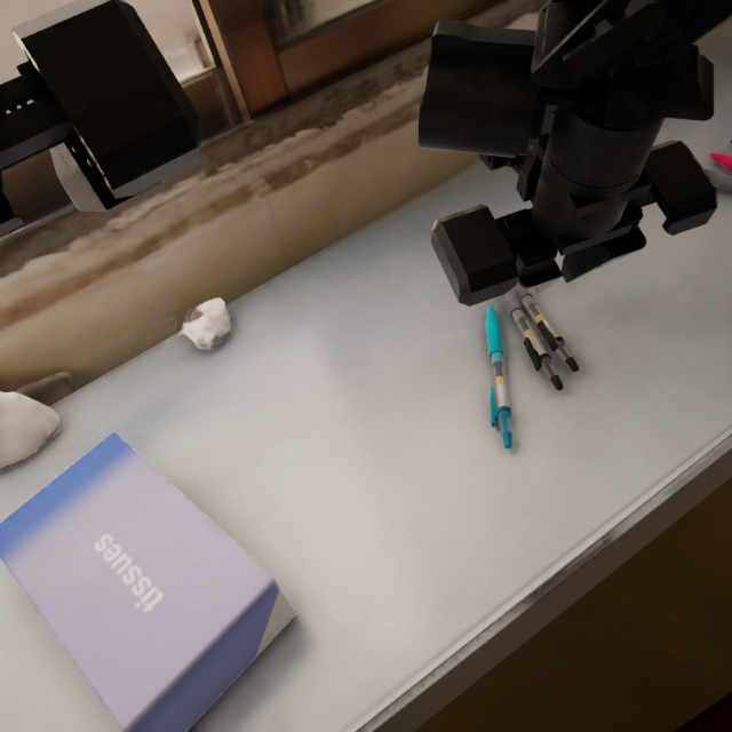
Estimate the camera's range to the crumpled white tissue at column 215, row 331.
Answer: About 62.7 cm.
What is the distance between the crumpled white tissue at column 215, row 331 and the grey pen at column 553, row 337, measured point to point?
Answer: About 29.7 cm.
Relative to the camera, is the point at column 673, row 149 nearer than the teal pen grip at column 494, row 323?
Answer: Yep.
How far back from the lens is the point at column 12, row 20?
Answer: About 55.1 cm.
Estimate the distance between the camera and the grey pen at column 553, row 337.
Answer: About 53.4 cm.
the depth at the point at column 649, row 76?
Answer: About 34.6 cm.
